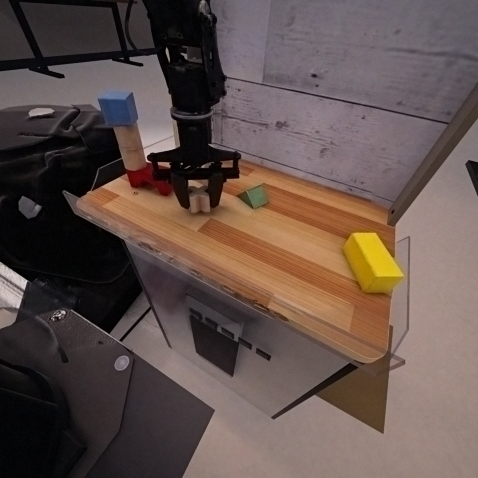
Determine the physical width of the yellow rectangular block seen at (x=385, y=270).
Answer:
About 4 centimetres.
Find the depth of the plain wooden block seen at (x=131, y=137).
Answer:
About 27 centimetres.
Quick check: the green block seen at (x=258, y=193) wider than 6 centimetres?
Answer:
No.
